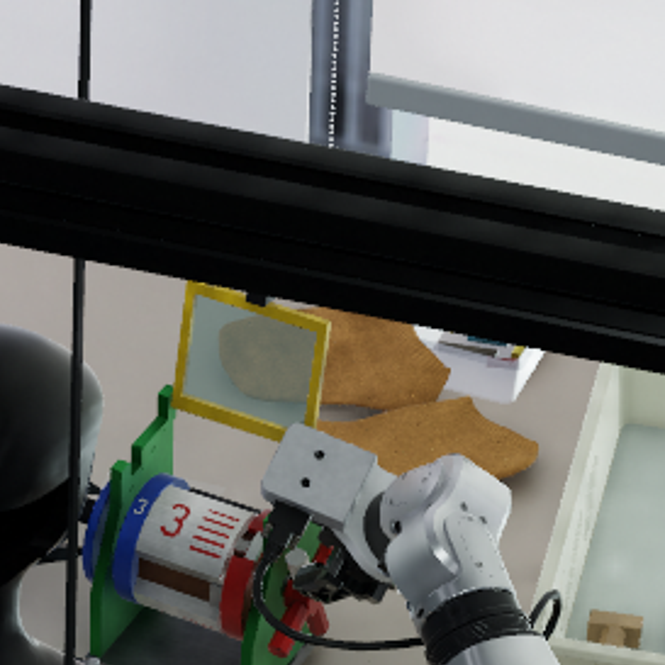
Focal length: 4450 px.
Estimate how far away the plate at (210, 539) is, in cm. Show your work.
True size: about 6.8 cm
Edges: (146, 518), (245, 552)
Apparent size = sqrt((245 - 146)^2 + (552 - 518)^2) = 105 px
Distance = focal length * true size / apparent size = 4450 * 6.8 / 105 = 288.2 cm
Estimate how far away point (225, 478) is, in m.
3.028
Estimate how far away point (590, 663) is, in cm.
274.0
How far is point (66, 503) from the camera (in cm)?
238.2
